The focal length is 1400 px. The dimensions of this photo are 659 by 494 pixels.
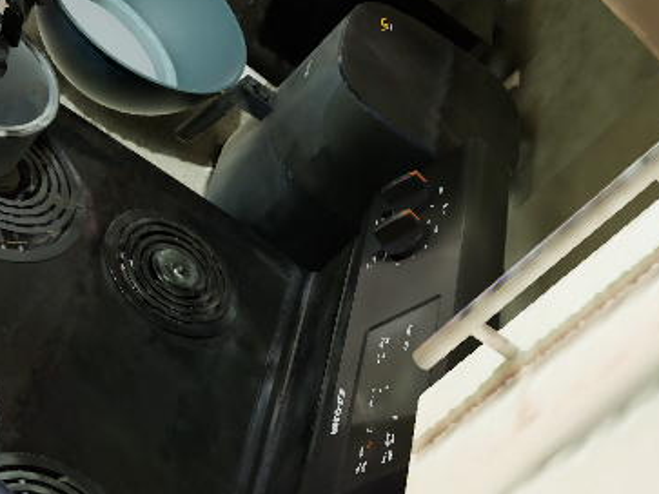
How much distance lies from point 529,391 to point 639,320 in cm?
7.4

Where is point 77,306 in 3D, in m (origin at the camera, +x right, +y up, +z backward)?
(-0.264, -0.062, -1.455)

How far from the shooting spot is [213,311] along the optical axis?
160.2 cm

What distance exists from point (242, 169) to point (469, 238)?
38.0 cm

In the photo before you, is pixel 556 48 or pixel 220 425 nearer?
pixel 220 425

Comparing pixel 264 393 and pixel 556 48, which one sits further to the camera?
pixel 556 48

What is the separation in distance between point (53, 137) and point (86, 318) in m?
0.258

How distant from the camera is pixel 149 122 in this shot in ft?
5.975

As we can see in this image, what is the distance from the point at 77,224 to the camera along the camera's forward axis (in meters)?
1.527

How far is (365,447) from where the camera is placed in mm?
1274

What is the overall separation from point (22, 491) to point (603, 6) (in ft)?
3.301

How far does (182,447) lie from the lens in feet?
4.670

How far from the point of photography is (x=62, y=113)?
63.96 inches

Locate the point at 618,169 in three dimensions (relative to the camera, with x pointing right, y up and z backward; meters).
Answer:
(0.302, 0.081, -1.502)

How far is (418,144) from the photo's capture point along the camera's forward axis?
5.247 ft

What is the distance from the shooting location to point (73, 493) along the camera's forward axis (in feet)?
4.208

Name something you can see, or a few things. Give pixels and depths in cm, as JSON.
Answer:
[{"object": "blue bowl", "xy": [200, 9], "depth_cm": 188.2}, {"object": "black air fryer", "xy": [316, 164], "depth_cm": 164.0}]
